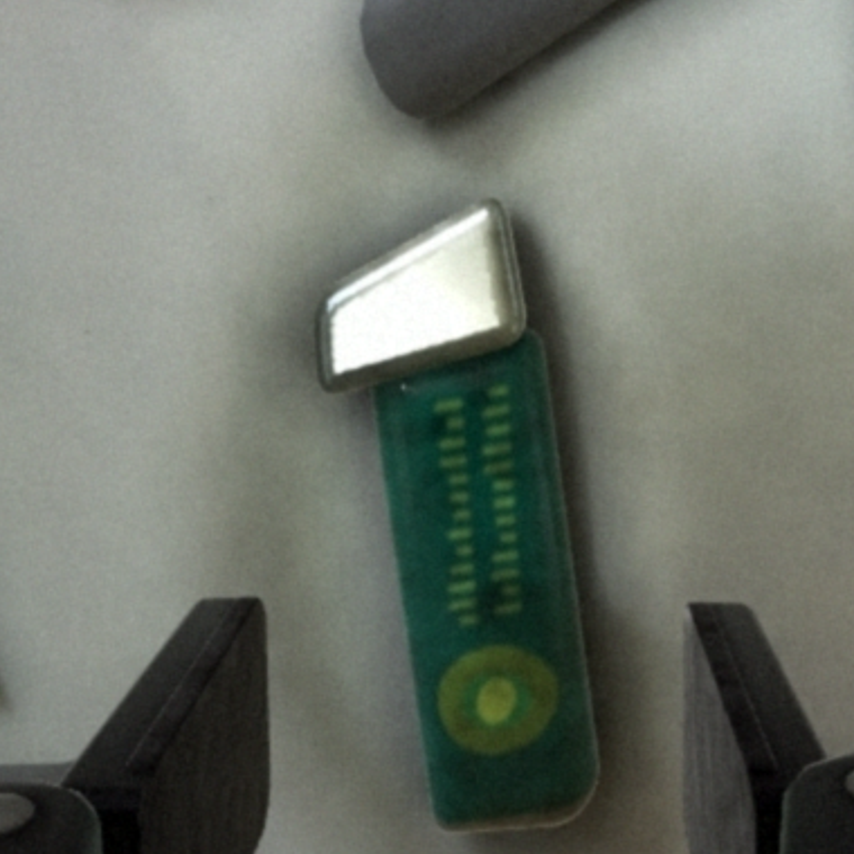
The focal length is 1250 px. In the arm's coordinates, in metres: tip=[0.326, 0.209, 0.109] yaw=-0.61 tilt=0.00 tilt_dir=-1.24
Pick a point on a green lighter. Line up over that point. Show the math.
Green lighter: at (470, 518)
Where the gripper would land: (494, 541)
Offset right in the picture ~ -0.003 m
Offset up in the picture ~ 0.003 m
Picture right, in the arm's axes = (cos(yaw), sin(yaw)) = (cos(-0.61), sin(-0.61)) = (0.820, -0.573)
Picture up, in the arm's axes = (-sin(yaw), cos(yaw)) = (0.573, 0.820)
Move = offset right * picture right + offset up * picture up = -0.003 * (0.820, -0.573) + 0.003 * (0.573, 0.820) = (-0.001, 0.004) m
Goal = tip + move = (0.326, 0.209) + (-0.001, 0.004) = (0.325, 0.213) m
Distance to move = sqrt((-0.001)**2 + 0.004**2) = 0.004 m
Lined up before the move (within 0.02 m)? 0.004 < 0.02, so yes
